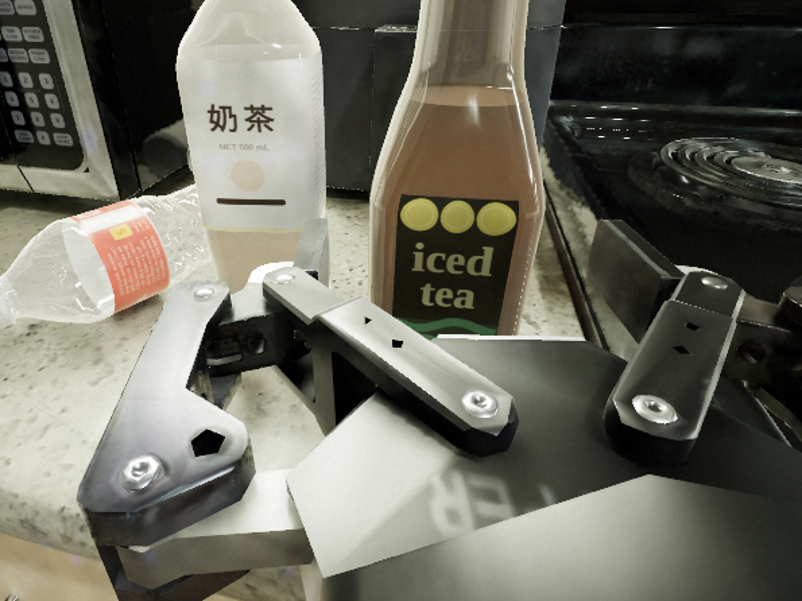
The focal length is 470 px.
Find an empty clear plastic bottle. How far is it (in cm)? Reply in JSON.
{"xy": [82, 267], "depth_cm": 25.9}
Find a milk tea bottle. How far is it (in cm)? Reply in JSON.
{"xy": [272, 170], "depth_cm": 21.0}
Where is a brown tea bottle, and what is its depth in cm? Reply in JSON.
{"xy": [450, 193], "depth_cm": 16.4}
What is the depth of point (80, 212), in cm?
44.0
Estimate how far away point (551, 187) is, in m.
0.435
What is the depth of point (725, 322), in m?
0.089
